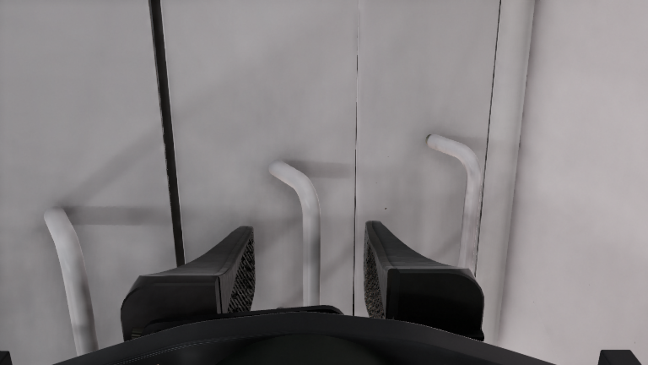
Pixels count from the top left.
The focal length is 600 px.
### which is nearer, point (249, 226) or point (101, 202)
Depth-wise, of point (249, 226) and point (101, 202), the nearer is point (101, 202).

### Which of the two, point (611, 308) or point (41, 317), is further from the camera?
Seen from the camera, of point (611, 308) and point (41, 317) the further one is point (611, 308).

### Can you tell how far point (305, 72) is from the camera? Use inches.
Looking through the camera, point (305, 72) is about 8.6 in away.

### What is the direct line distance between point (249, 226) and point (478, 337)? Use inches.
The actual distance between point (249, 226) and point (478, 337) is close to 4.0 in.

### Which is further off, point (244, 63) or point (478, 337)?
Looking at point (244, 63) and point (478, 337), the one further back is point (244, 63).

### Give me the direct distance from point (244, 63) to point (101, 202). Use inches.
The distance of point (244, 63) from point (101, 202) is about 2.6 in.

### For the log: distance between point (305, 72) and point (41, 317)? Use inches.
distance from point (305, 72) to point (41, 317) is roughly 4.8 in

